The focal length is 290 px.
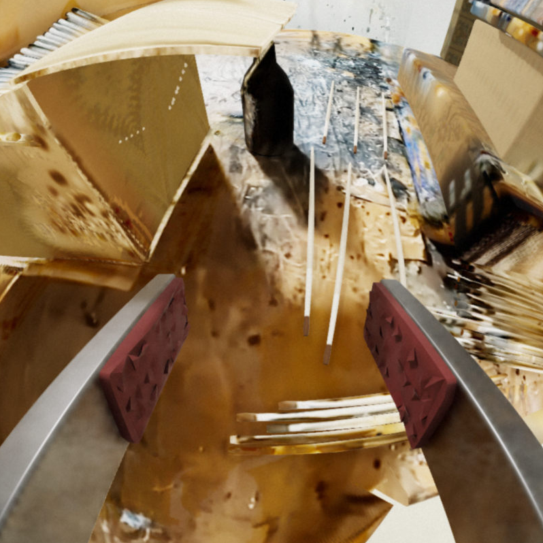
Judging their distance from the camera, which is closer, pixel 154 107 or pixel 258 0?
pixel 258 0

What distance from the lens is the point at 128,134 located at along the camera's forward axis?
0.157m

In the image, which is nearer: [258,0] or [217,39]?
[217,39]

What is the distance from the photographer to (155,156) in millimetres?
201

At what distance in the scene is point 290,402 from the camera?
0.159 meters

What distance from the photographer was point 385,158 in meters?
0.282

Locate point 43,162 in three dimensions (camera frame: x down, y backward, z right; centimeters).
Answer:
(-6.1, -11.0, -12.0)

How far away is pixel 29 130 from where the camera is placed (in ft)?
0.287

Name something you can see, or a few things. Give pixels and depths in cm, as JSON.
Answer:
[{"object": "thin paint brush", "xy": [400, 253], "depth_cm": 21.6}, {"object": "paint brushes", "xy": [309, 414], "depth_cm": 15.5}, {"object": "black bottle", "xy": [270, 122], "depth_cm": 24.4}]

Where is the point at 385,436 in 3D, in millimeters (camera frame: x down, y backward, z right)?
(102, -148, 73)

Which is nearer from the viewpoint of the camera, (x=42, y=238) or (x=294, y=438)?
(x=294, y=438)

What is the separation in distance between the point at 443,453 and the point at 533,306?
10.95 inches

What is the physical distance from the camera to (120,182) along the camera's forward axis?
0.162 metres

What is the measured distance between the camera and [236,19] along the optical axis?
8.1 cm

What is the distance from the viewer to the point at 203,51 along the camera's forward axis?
65 mm

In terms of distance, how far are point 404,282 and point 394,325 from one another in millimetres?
166

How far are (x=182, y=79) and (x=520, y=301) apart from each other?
1.197 ft

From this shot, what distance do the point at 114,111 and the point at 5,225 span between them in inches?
5.66
